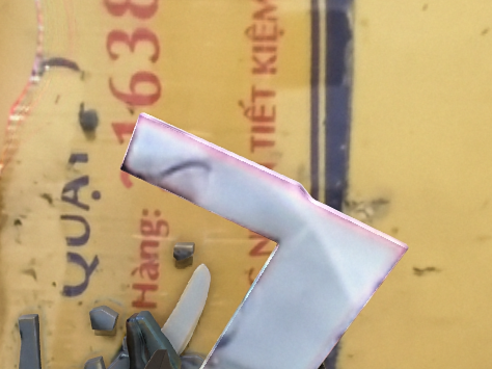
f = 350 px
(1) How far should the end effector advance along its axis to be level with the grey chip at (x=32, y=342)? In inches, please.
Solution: Around 3.0 inches forward.
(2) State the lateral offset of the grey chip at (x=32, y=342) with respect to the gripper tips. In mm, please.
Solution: Roughly 139 millimetres left for the grey chip at (x=32, y=342).
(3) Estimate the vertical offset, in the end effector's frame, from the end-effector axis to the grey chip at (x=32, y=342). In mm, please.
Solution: The gripper's vertical error to the grey chip at (x=32, y=342), expressed in its own frame, is 110 millimetres down.
